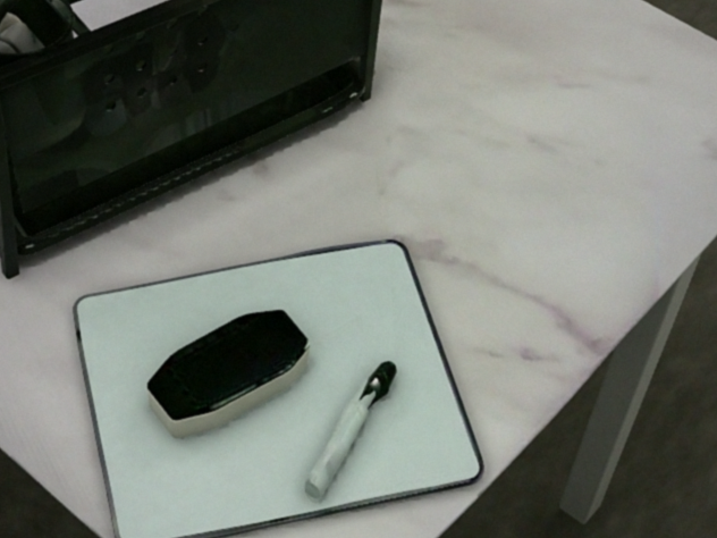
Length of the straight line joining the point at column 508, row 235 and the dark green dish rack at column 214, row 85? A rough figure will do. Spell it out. ten inches
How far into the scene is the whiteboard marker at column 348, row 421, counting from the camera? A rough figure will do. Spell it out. thirty-nine inches
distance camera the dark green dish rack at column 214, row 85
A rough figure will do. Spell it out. forty-three inches
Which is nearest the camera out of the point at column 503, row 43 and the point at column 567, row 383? the point at column 567, row 383
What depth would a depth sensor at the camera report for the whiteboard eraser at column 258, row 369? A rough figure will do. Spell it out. forty inches
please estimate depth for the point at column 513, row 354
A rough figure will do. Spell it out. forty-two inches
